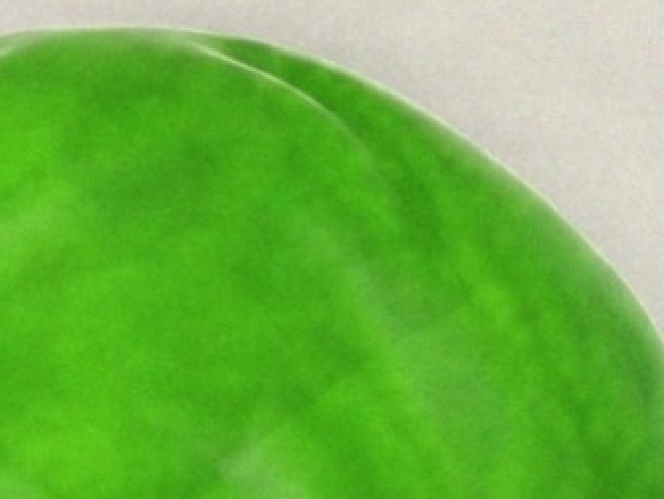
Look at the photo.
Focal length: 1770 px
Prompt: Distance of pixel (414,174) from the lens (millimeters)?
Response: 112 millimeters

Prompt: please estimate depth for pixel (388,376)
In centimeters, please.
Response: 10.4 centimeters

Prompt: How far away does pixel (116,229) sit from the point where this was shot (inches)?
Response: 4.2 inches

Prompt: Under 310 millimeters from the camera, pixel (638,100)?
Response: Yes

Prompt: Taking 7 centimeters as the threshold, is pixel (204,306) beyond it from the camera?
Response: Yes

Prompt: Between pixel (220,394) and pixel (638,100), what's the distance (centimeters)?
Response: 8.5 centimeters

